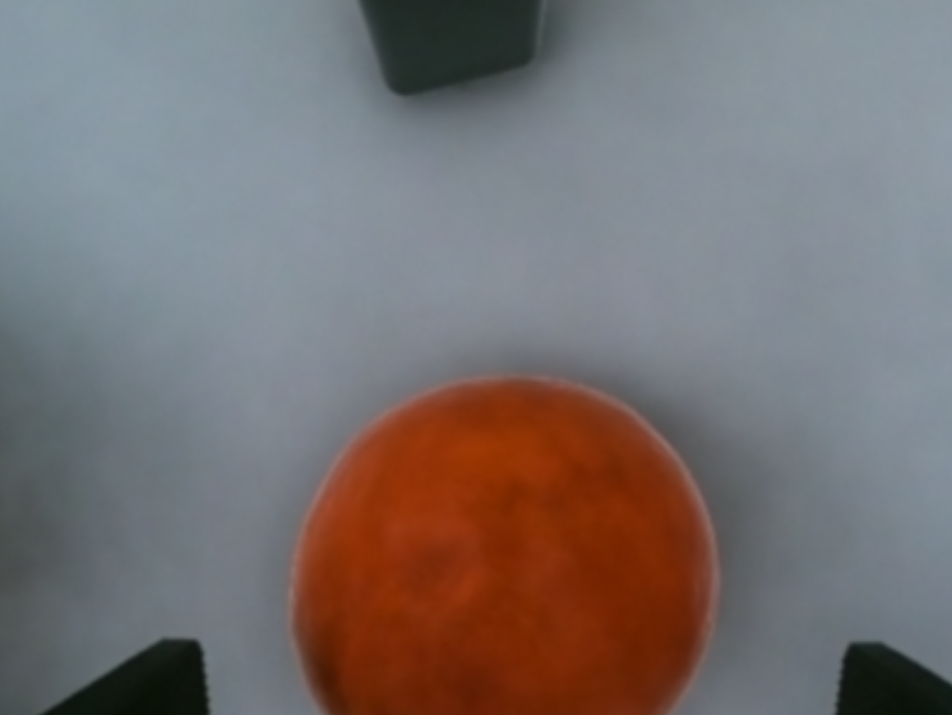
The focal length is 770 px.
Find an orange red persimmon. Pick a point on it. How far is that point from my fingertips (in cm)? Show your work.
Where the fingertips would meet: at (524, 692), depth ≈ 12.2 cm
Orange red persimmon: at (551, 598), depth ≈ 11.1 cm
Forward = object depth − fingertip depth = 11.1 − 12.2 = -1.1 cm
Right of the fingertips ≈ 0.4 cm
Down from the fingertips ≈ -1.6 cm
Distance = √(forward² + right² + down²) = √((-1.1)² + 0.4² + (-1.6)²) = 2.0 cm
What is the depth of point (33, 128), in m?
0.161
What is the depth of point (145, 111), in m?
0.161
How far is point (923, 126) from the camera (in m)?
0.168
